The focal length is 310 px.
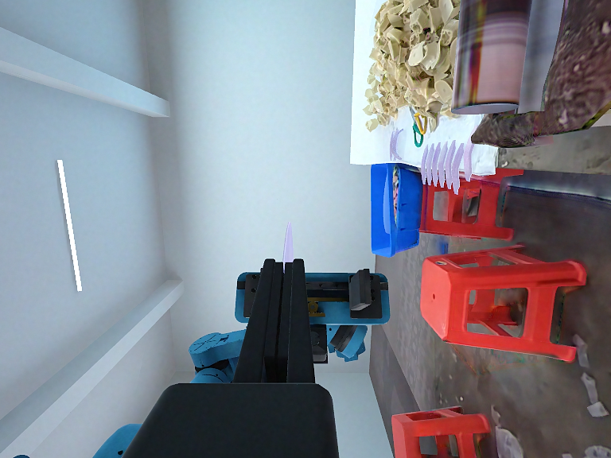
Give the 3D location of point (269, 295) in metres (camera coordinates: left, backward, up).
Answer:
(0.012, -0.104, -0.022)

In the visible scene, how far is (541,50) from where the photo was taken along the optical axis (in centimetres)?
17.7

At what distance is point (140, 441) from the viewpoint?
34 millimetres

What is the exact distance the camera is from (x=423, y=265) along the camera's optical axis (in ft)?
4.884

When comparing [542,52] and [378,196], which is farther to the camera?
[378,196]

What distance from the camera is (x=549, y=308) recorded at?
1.185 metres

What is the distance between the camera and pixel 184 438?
34 millimetres

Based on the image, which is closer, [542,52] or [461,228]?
[542,52]

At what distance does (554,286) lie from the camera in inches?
46.04

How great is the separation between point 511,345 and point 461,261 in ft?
1.398

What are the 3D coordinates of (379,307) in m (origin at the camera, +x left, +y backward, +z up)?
(-0.065, -0.272, -0.068)

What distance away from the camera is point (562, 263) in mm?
1197

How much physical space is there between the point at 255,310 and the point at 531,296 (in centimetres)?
141.9

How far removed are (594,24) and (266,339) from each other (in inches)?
7.73

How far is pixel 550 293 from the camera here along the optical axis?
1.178 m

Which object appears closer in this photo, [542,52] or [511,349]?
[542,52]

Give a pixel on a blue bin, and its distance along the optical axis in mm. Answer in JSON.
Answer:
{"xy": [398, 242], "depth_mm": 1506}

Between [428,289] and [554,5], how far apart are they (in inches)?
54.83

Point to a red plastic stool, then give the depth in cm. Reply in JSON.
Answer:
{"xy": [531, 274], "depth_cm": 117.6}
